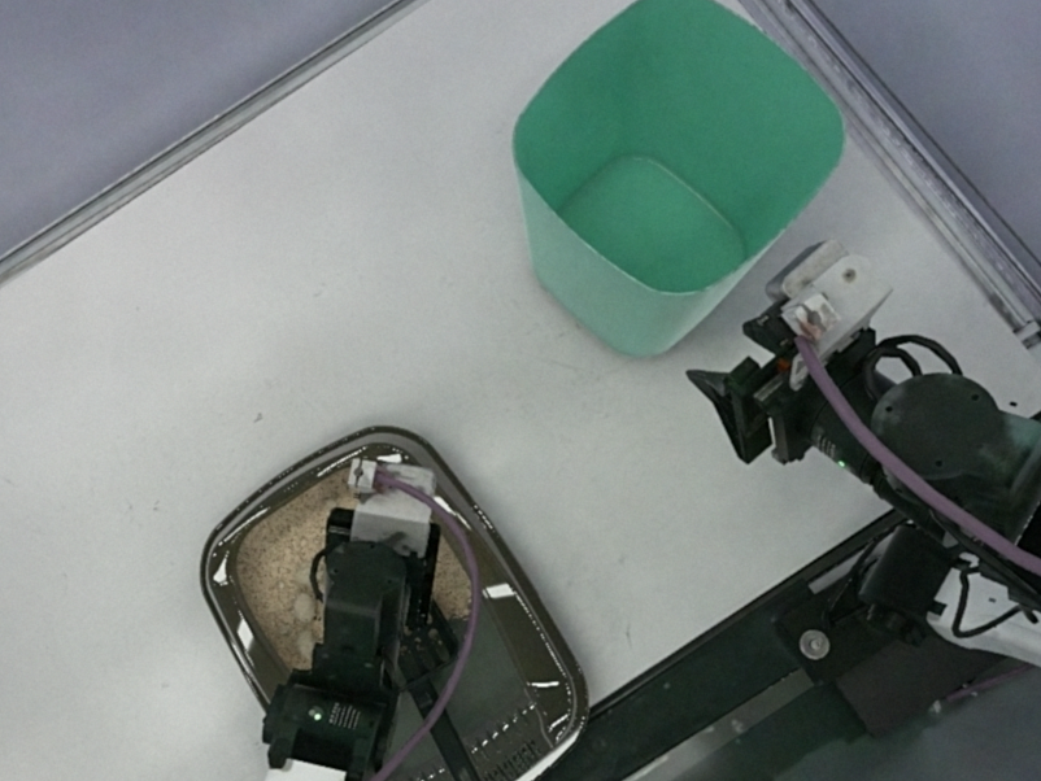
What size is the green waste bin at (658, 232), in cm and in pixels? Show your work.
Real size ≈ 28.5 cm
Edge pixels: (545, 287), (772, 37)
Size in the image = √((772 − 545)² + (287 − 37)²) = 338 px
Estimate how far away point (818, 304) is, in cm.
52.0
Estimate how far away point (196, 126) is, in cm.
112.4
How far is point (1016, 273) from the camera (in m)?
0.999
